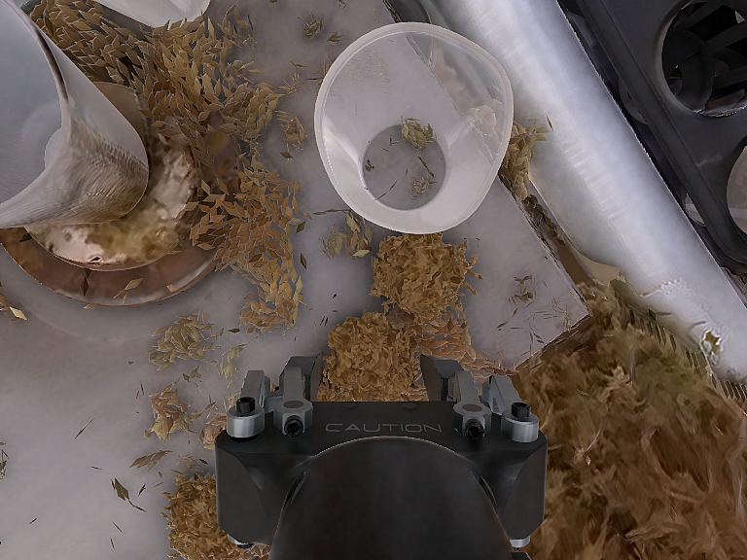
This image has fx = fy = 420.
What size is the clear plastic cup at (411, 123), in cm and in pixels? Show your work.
Real size ≈ 7.9 cm
Opposite edges: (372, 222), (449, 30)
Apparent size = √((449 - 372)² + (222 - 30)²) = 207 px
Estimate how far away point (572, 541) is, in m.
0.207
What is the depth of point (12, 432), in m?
0.240
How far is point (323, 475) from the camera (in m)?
0.084
